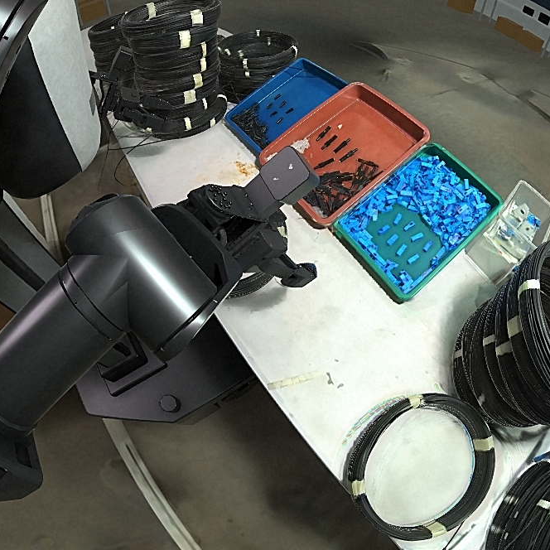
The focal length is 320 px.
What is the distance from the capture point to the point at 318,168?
0.742 meters

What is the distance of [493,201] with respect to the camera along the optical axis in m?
0.568

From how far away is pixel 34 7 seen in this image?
0.099 meters

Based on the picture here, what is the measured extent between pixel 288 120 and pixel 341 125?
0.155 metres

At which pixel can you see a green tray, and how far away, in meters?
[386,216], 0.662 meters

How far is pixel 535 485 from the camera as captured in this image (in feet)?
1.135

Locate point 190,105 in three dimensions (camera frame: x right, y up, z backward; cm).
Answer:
(-23.7, 45.5, -76.5)

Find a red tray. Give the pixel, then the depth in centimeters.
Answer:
(363, 113), 73.7 centimeters

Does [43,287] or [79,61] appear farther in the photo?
[79,61]

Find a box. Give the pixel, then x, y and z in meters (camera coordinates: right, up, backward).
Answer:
(486, 260), at (0.468, 0.023, -0.601)

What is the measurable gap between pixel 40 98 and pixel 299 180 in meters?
0.282

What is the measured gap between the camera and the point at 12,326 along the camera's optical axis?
185mm

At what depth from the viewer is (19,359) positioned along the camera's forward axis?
0.176 metres

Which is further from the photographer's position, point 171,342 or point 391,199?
point 391,199

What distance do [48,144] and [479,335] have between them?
67.1 cm

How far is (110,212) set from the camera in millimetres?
207

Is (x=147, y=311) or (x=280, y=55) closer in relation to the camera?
(x=147, y=311)

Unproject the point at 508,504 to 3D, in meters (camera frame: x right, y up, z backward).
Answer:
(0.411, -0.433, -0.366)

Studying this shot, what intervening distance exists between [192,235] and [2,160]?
0.239m

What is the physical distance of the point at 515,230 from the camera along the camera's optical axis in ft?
1.587
